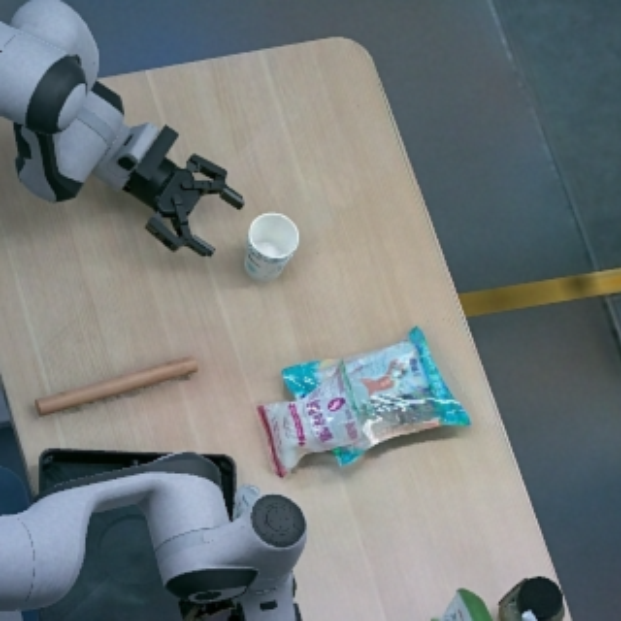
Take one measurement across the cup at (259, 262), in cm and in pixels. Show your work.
Physical span ≈ 5.7 cm
Opposite edges: (246, 258), (283, 269)
Span in the image = √((283 − 246)² + (269 − 258)²) = 39 px
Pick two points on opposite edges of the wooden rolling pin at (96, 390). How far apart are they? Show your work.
Physical span ≈ 24.3 cm
Opposite edges: (36, 408), (197, 362)
Span in the image = √((197 − 36)² + (408 − 362)²) = 167 px
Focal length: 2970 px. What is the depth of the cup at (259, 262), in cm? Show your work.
Depth = focal length × physical span / span in the image = 2970 × 5.7 / 39 = 434.1 cm
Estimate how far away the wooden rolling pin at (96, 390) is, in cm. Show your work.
Depth = focal length × physical span / span in the image = 2970 × 24.3 / 167 = 432.2 cm
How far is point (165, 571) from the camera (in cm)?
354.3
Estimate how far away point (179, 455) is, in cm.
358.3
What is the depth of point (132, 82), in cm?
448.7
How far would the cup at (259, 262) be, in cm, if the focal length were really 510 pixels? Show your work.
Depth = focal length × physical span / span in the image = 510 × 5.7 / 39 = 74.5 cm
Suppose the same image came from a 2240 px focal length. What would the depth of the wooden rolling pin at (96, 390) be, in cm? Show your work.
Depth = focal length × physical span / span in the image = 2240 × 24.3 / 167 = 325.9 cm
